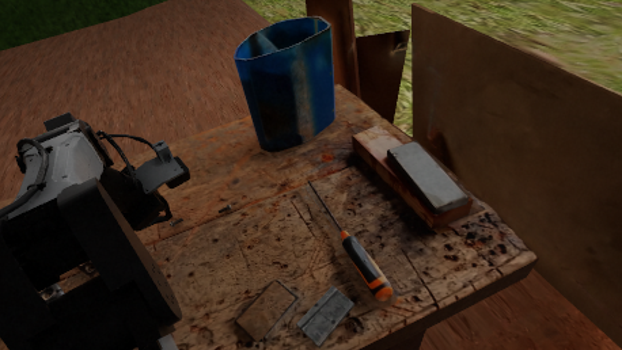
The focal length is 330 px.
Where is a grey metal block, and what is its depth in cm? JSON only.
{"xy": [319, 326], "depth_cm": 48.4}
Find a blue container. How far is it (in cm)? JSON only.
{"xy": [300, 83], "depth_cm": 69.3}
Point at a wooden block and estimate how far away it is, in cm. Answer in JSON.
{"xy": [379, 144], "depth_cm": 69.7}
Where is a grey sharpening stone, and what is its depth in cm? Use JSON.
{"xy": [443, 197], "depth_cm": 55.0}
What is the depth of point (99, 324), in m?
0.223
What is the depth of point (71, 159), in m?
0.306
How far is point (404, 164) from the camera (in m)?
0.618
